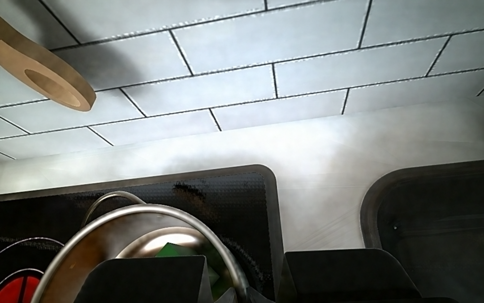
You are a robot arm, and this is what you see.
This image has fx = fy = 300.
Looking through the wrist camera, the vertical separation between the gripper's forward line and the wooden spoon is 113 mm up.
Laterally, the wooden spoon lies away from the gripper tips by 93 mm to the left.
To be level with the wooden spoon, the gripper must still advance 30 mm.
